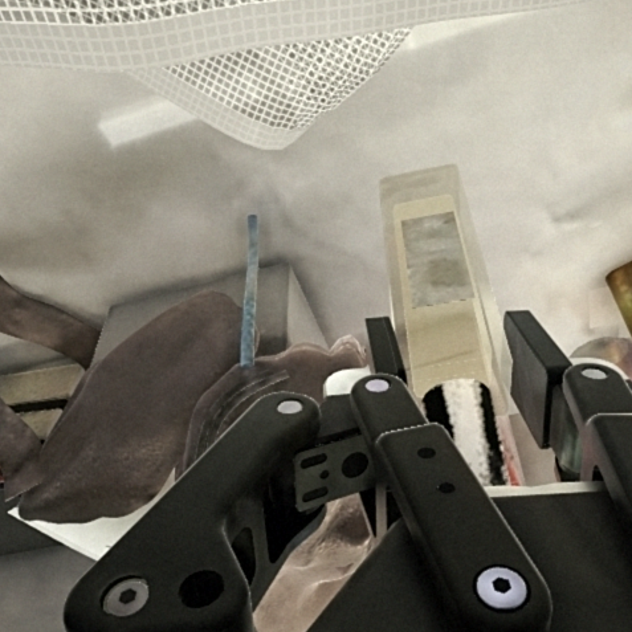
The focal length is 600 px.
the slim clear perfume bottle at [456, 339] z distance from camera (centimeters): 14.9
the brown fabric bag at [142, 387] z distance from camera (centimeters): 22.7
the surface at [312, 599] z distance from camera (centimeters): 29.3
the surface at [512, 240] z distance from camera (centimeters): 27.5
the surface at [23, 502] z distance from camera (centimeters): 25.5
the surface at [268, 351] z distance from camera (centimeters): 24.7
